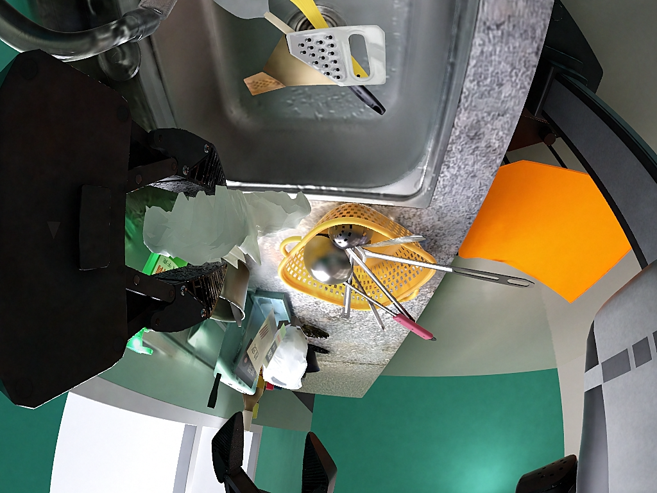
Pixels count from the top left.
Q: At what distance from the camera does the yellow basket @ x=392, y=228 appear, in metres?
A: 0.416 metres.
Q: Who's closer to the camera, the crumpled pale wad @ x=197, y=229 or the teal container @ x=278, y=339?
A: The crumpled pale wad.
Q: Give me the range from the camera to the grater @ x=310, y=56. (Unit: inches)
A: 15.1 inches.
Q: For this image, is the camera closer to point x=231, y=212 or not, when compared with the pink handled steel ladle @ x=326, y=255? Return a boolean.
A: True
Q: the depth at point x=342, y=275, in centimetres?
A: 47.1 centimetres.
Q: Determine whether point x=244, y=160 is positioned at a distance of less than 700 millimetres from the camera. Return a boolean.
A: True
